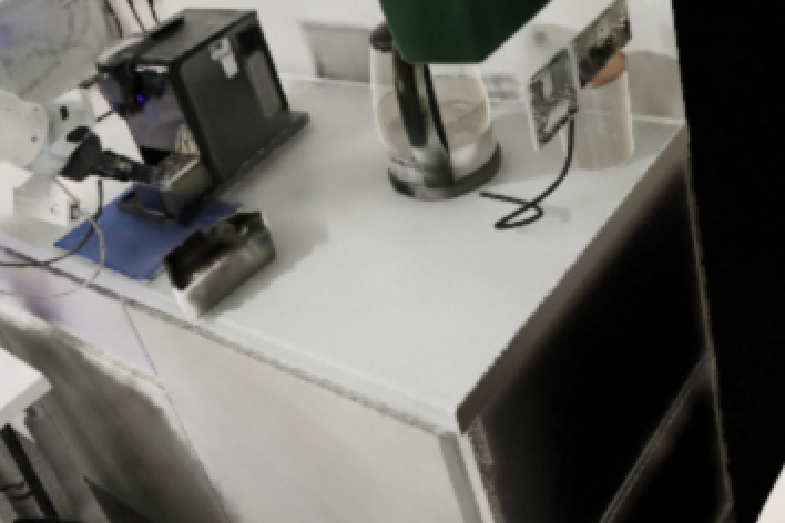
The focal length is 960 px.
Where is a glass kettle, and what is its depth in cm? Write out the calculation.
Location: (460, 147)
Endpoints: (374, 118), (486, 95)
Apparent span = sqrt((486 - 374)^2 + (118 - 95)^2) = 114 px
True span ≈ 15.4 cm
Depth = focal length * true span / apparent span = 960 * 15.4 / 114 = 129.7 cm
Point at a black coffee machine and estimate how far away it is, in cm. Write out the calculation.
Location: (176, 87)
Endpoints: (146, 31), (228, 190)
Apparent span = sqrt((228 - 146)^2 + (190 - 31)^2) = 179 px
True span ≈ 27.8 cm
Depth = focal length * true span / apparent span = 960 * 27.8 / 179 = 149.1 cm
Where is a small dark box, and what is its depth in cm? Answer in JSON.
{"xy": [216, 267], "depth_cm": 124.6}
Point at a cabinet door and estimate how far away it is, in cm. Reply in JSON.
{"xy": [118, 408], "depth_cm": 173.5}
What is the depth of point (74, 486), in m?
1.618
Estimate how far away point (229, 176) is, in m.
1.505
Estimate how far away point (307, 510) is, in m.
1.402
